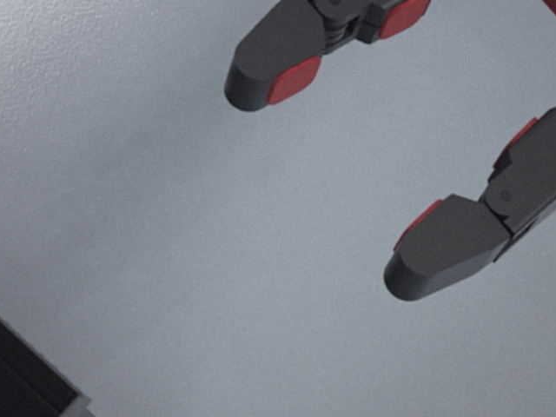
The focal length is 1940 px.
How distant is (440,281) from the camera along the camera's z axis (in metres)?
0.96

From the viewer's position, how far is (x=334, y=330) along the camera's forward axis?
75.64 inches

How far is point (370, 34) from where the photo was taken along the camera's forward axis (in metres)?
1.02

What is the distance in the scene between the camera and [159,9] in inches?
78.93

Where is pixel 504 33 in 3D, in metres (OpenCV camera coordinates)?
(0.230, -0.178, 1.971)

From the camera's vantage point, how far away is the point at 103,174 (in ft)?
6.47

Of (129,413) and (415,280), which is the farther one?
(129,413)

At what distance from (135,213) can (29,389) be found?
0.73 m

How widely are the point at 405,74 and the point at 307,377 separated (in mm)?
325

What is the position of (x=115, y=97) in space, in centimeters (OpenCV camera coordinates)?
(-16.6, -11.4, 198.9)

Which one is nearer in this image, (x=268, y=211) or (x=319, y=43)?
(x=319, y=43)

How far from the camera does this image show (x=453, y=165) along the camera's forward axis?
1.95 meters

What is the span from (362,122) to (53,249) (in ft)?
1.11

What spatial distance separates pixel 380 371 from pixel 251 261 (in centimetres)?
16.9

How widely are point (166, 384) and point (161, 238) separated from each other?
0.15 meters

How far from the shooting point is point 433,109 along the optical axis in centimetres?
196.0

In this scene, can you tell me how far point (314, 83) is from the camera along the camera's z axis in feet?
6.48

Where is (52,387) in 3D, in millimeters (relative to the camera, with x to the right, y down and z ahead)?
(-145, 115, 1241)

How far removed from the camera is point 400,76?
1970 millimetres

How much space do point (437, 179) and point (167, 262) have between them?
0.28 meters

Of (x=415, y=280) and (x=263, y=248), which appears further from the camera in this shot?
(x=263, y=248)
